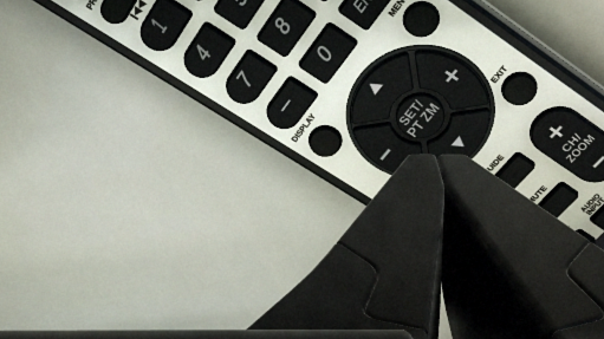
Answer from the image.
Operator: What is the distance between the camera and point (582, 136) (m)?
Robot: Roughly 0.149 m from the viewpoint.
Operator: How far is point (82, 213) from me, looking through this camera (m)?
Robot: That's 0.197 m.
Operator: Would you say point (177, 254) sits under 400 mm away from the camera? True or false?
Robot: True.
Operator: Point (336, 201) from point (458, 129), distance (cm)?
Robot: It comes to 4.8 cm.
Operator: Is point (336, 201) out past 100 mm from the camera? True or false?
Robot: True.
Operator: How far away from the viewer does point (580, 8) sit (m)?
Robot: It's 0.160 m away.
